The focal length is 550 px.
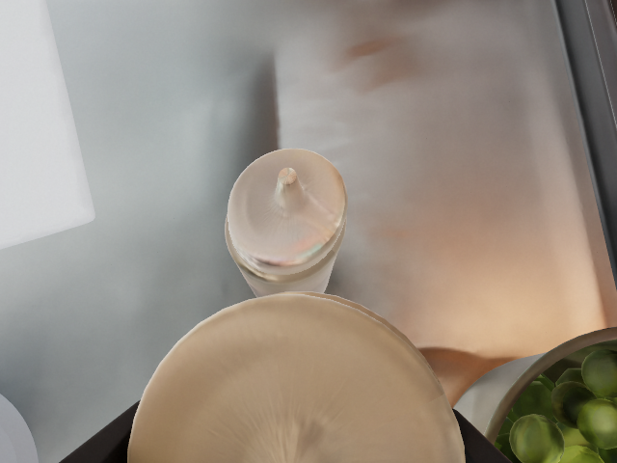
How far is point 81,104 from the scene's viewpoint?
1.269 ft

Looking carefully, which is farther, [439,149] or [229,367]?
[439,149]

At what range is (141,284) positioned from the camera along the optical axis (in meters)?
0.355

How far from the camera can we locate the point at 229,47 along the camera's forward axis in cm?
40.0

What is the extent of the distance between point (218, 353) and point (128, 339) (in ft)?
0.924

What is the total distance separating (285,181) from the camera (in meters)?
0.179

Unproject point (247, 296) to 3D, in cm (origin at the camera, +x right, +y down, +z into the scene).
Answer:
(-3.9, 4.2, 35.4)

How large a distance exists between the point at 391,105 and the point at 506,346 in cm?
17.8

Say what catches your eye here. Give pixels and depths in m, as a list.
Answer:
- beige squeeze bottle (285, 238): 0.200 m
- lime (597, 416): 0.261 m

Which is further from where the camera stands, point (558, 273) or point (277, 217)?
point (558, 273)

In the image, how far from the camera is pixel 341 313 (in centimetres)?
8.9

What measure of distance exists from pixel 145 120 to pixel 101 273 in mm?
110

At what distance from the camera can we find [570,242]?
36.7 centimetres

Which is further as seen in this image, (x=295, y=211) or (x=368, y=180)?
(x=368, y=180)

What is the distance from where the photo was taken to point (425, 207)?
371mm

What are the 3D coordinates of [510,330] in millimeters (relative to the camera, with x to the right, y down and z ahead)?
(127, 62, 352)

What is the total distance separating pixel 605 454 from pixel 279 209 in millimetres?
217

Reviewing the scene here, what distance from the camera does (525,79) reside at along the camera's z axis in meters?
0.397
